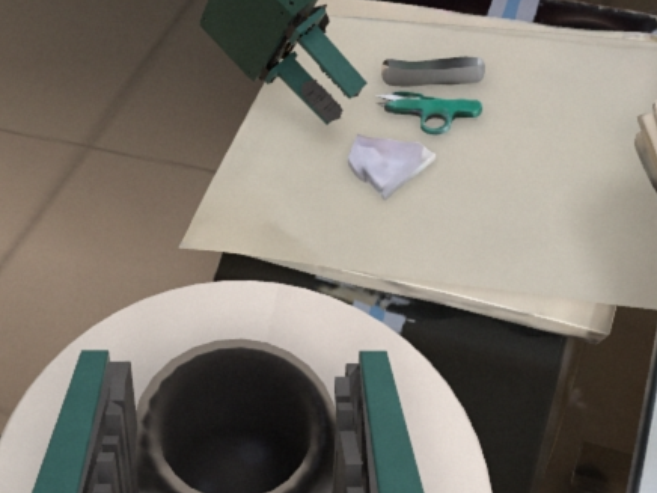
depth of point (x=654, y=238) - 83.2 cm
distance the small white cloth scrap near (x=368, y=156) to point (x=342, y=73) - 9.6 cm
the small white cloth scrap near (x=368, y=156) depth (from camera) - 91.4 cm
